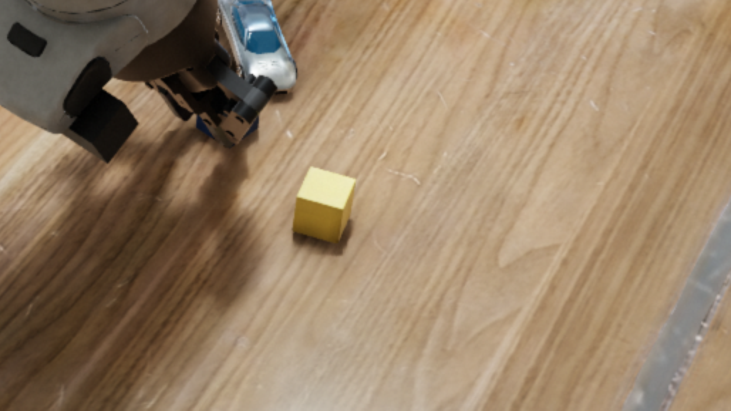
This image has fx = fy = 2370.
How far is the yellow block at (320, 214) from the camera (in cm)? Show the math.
True size ~ 3.5 cm
Edge pixels: (314, 237), (332, 173)
Size in pixels = sqrt((332 - 314)**2 + (237 - 173)**2) = 66 px
Depth = focal length * true size / size in pixels = 2370 * 3.5 / 66 = 125.7 cm
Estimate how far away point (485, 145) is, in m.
1.335
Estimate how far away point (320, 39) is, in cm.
139.3
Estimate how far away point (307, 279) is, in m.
1.242
